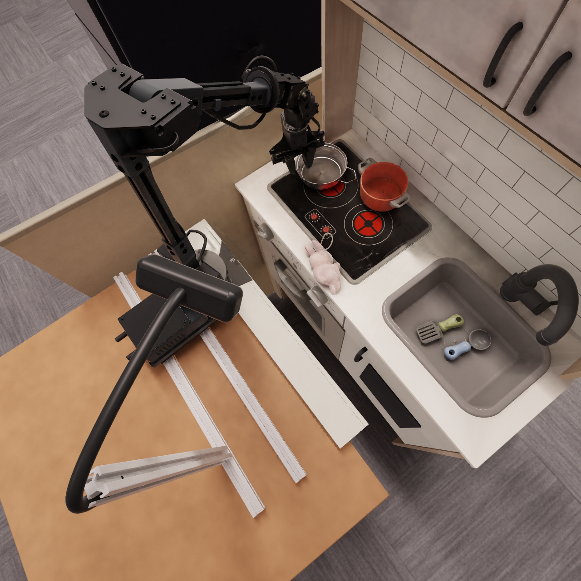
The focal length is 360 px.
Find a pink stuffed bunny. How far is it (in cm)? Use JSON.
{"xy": [330, 276], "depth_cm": 61.2}
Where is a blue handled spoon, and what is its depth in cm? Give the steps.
Pixel: (482, 339)
Endpoints: (444, 351), (490, 336)
Span in pixels = √((490 − 444)² + (351 − 336)²) = 48 px
Physical span ≈ 8.5 cm
Distance = focal length × physical span / span in pixels = 360 × 8.5 / 48 = 63.8 cm
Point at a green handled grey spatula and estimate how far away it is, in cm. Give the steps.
Pixel: (451, 324)
Endpoints: (418, 336), (462, 318)
Span in pixels = √((462 − 418)² + (336 − 318)²) = 48 px
Physical span ≈ 8.4 cm
Distance = focal length × physical span / span in pixels = 360 × 8.4 / 48 = 63.0 cm
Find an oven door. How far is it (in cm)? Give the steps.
Pixel: (272, 254)
Endpoints: (260, 241), (342, 345)
Span in pixels = √((342 − 260)² + (345 − 241)²) = 132 px
Physical span ≈ 33.0 cm
Distance = focal length × physical span / span in pixels = 360 × 33.0 / 132 = 90.0 cm
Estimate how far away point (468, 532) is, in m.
1.02
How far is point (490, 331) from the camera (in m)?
0.65
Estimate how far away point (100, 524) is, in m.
0.57
